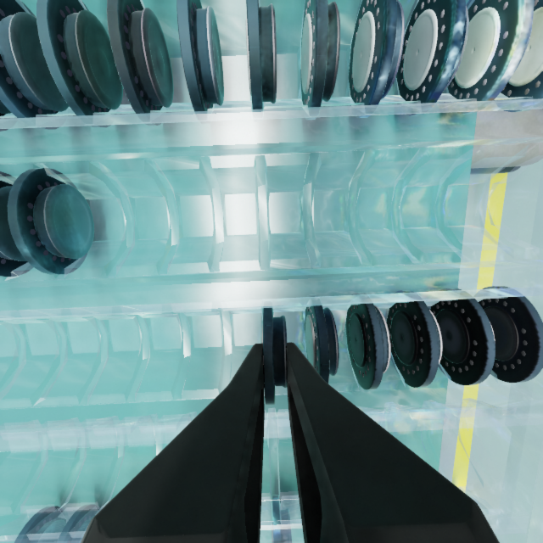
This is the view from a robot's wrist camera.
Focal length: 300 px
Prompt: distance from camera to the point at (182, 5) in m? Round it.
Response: 0.08

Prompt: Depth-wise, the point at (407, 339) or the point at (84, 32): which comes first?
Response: point at (84, 32)

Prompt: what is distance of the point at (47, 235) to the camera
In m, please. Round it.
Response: 0.10

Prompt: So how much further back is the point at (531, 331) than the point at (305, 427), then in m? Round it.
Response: 0.04

